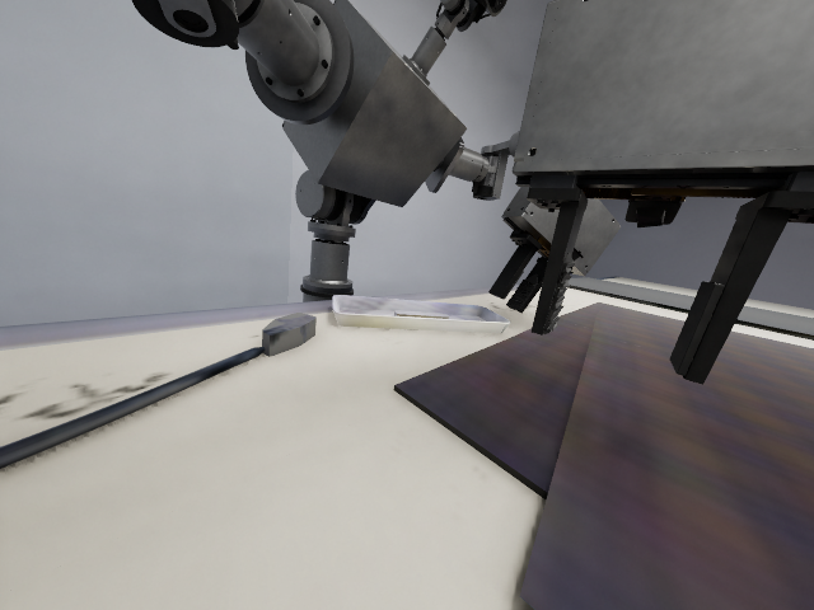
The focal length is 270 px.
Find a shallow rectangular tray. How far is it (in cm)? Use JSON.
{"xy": [372, 311], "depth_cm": 36.0}
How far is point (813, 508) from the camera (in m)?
0.133
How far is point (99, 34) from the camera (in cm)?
74.6
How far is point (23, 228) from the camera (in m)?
0.742
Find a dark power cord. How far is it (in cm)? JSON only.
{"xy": [293, 332], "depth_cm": 22.7}
